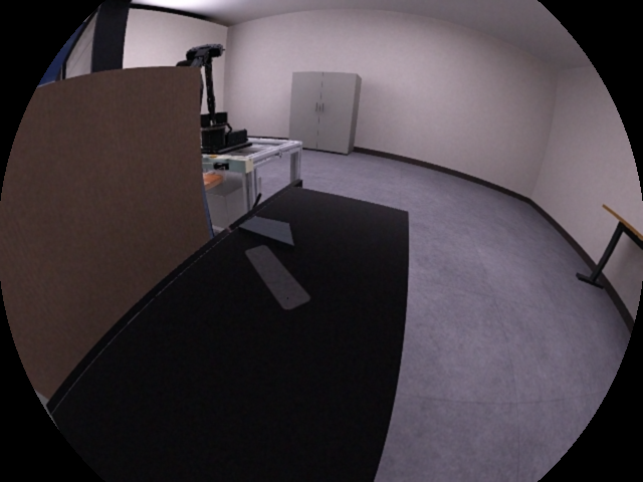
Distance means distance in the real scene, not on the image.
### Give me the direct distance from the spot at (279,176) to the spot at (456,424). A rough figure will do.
around 2.27 meters

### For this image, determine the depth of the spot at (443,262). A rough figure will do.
around 1.15 meters

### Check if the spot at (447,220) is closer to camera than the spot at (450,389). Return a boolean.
false

